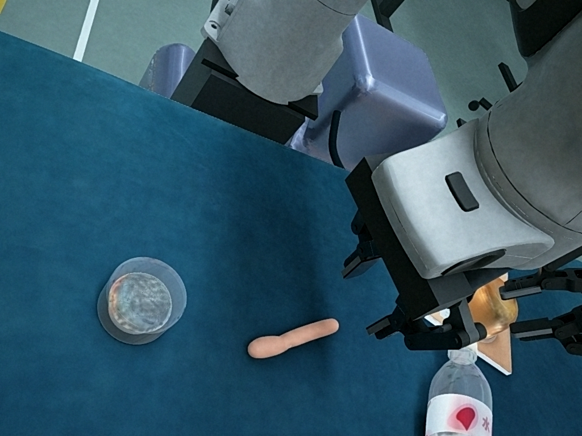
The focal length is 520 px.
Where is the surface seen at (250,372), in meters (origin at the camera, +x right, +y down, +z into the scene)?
(-0.035, 0.133, 0.451)

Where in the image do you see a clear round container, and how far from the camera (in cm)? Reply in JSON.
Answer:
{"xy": [140, 338], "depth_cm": 39.3}

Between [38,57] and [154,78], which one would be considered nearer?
[38,57]

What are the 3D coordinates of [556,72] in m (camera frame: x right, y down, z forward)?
(0.116, -0.063, 0.227)

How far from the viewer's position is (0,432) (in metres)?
0.328

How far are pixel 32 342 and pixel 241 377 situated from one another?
166mm

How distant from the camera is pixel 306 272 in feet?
1.805

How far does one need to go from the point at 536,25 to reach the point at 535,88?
35 millimetres

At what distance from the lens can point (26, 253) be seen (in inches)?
15.60

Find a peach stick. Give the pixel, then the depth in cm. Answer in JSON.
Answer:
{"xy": [284, 340], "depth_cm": 46.9}

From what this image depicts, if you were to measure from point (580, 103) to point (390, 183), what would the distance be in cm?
8.9

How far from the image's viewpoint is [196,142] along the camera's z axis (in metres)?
0.560

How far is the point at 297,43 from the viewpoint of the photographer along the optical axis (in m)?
0.620

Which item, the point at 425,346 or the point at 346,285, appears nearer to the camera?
the point at 425,346

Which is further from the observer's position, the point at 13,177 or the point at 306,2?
the point at 306,2

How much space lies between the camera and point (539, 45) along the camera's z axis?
0.254 meters

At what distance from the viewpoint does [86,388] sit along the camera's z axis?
1.212 feet

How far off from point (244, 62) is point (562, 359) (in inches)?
23.73

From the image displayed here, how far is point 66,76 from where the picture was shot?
508 millimetres
